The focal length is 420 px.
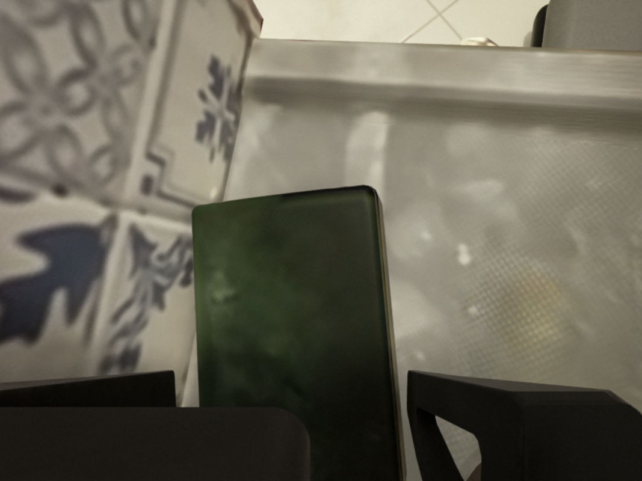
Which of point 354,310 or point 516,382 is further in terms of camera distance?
point 354,310

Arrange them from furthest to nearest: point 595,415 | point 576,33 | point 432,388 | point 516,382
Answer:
point 576,33
point 432,388
point 516,382
point 595,415

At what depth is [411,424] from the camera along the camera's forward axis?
0.432 feet

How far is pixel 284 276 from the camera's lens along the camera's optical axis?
0.139 meters

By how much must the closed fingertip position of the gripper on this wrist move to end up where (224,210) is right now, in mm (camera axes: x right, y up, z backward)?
(-24, 61, -6)

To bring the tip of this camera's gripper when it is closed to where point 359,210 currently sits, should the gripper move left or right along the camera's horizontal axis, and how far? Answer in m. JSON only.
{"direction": "right", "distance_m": 0.023}

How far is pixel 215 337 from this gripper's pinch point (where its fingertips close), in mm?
31

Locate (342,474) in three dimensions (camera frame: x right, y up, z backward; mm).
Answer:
(6, -72, -130)

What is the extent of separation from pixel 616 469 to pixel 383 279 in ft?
0.267

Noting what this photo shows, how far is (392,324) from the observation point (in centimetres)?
15.2

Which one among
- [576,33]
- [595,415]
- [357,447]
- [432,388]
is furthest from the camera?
[576,33]

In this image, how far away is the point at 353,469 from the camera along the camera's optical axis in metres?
0.129

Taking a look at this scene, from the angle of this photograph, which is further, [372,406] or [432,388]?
[372,406]

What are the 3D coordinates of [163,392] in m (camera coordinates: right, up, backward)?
(-0.049, -0.047, -0.131)

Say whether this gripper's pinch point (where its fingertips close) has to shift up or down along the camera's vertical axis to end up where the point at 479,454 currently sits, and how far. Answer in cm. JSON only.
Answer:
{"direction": "down", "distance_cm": 2.5}

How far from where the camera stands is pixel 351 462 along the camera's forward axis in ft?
0.425

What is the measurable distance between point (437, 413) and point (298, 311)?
53 mm

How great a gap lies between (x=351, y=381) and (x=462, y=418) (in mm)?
49

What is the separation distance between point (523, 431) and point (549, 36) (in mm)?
902

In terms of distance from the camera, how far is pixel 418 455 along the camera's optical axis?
123 millimetres

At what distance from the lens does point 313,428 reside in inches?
5.22

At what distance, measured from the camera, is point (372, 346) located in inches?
5.19

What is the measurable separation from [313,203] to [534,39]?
924 mm

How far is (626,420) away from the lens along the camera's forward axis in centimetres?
6.4

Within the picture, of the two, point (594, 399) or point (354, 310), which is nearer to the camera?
point (594, 399)

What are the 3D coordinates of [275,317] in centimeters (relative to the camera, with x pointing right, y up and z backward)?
(-1.5, -2.6, -13.9)
